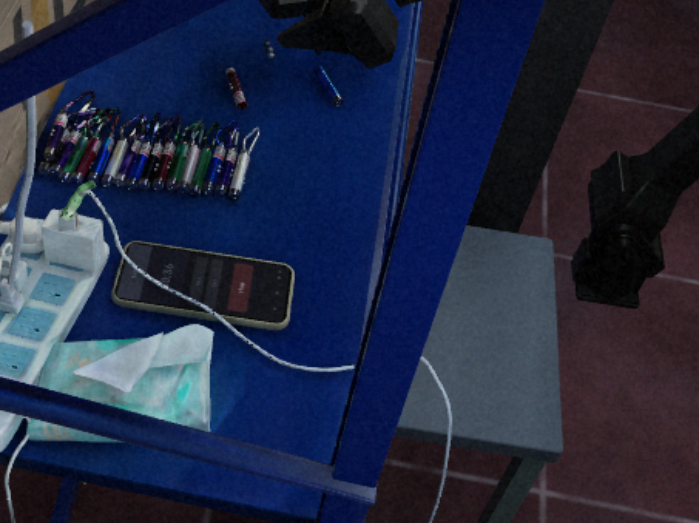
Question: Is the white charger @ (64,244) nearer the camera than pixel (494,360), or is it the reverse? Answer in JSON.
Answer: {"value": "white charger @ (64,244)"}

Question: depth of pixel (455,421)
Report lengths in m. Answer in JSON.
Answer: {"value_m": 1.416}

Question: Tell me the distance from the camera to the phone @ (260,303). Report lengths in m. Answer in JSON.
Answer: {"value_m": 0.989}

